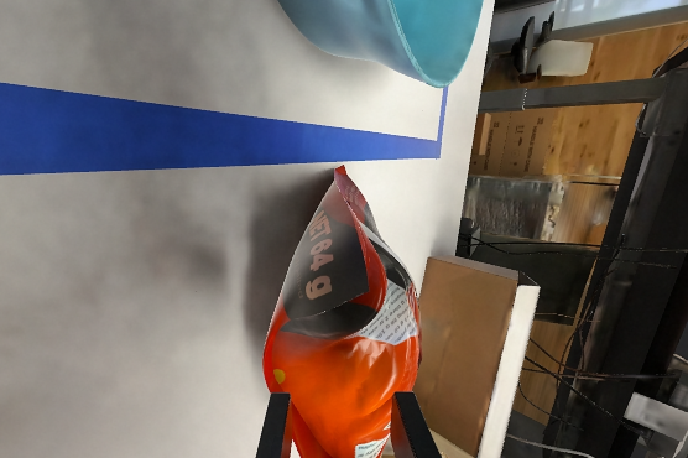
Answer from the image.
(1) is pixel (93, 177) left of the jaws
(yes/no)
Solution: yes
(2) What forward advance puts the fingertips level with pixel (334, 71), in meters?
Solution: about 0.111m
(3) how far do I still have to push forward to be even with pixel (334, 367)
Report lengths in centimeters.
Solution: about 2.3cm
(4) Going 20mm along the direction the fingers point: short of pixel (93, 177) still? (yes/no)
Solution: no
